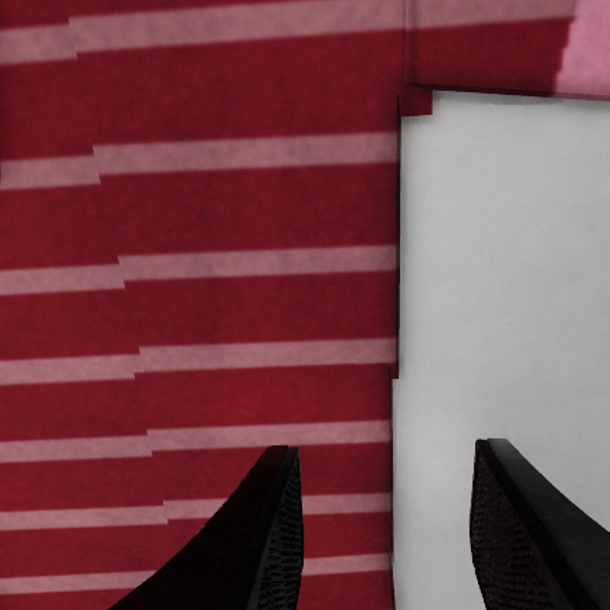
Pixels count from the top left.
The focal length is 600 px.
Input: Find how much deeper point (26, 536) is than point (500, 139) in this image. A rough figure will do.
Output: Roughly 0.04 m.
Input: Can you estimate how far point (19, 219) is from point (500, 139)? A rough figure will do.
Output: Roughly 0.12 m.
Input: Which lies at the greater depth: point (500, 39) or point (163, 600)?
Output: Point (500, 39).
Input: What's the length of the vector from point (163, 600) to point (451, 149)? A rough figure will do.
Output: Roughly 0.12 m.
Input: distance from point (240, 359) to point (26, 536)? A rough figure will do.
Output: Roughly 0.10 m.
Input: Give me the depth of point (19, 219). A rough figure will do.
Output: Roughly 0.16 m.
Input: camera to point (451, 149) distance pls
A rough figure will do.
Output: Roughly 0.15 m.
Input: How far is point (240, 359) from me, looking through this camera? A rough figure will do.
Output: Roughly 0.16 m.
